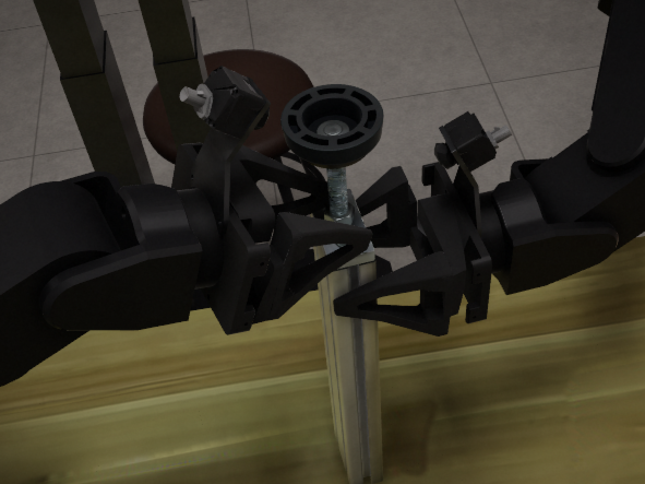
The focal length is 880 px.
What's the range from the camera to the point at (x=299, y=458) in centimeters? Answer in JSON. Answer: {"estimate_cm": 80.6}
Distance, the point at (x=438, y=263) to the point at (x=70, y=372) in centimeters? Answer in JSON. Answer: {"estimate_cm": 48.4}
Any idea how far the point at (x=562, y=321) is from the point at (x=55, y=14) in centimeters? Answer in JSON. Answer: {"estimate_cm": 57.7}
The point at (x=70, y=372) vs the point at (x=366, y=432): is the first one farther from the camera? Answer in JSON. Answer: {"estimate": true}
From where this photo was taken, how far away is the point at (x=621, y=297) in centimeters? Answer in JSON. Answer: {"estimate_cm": 89.4}
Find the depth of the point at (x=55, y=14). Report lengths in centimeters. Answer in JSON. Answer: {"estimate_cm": 82.7}
